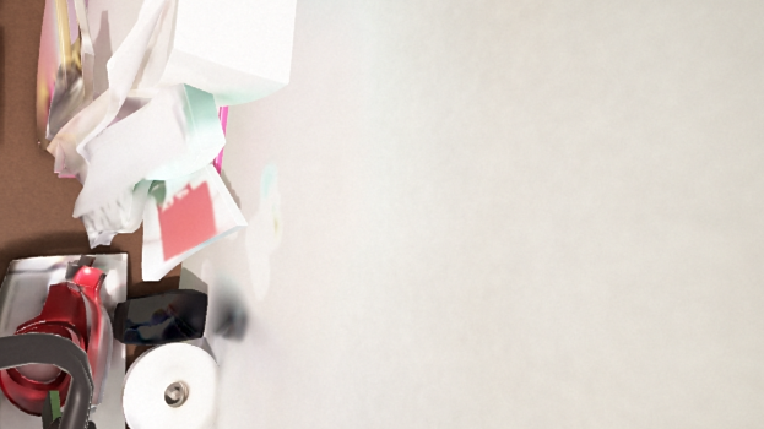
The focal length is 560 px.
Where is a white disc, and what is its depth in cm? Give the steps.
Location: (160, 360)
Edges: (121, 391), (216, 398)
Span in pixels = sqrt((216 - 121)^2 + (398 - 391)^2) = 95 px
Real span ≈ 10.4 cm
Depth = focal length * real span / span in pixels = 560 * 10.4 / 95 = 61.3 cm
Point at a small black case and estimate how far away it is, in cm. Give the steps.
Location: (189, 305)
Edges: (114, 317), (206, 317)
Span in pixels = 206 - 114 = 92 px
Real span ≈ 10.7 cm
Depth = focal length * real span / span in pixels = 560 * 10.7 / 92 = 65.1 cm
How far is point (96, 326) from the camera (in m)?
0.615
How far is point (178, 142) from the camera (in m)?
0.472
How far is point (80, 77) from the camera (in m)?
0.511
